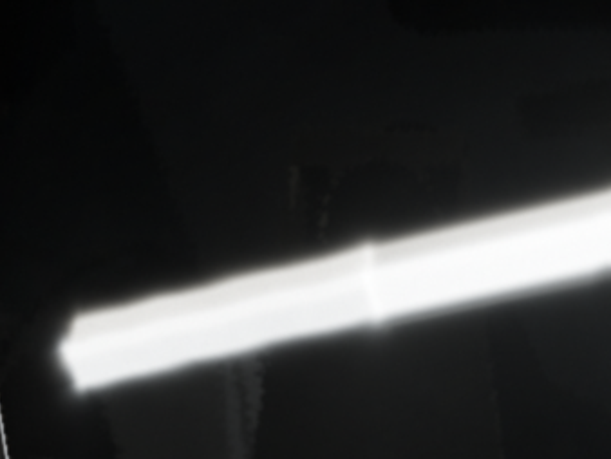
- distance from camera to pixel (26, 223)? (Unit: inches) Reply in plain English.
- The camera sees pixel (26, 223) at a depth of 6.0 in.
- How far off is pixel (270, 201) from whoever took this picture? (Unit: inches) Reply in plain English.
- The camera is separated from pixel (270, 201) by 5.9 in.
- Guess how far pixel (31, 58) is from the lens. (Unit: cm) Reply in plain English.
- The depth of pixel (31, 58) is 14.2 cm.
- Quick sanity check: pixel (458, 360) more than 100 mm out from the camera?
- Yes.
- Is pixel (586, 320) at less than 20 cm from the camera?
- Yes.
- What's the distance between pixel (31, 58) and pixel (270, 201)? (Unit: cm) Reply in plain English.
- The Euclidean distance from pixel (31, 58) to pixel (270, 201) measures 2.6 cm.
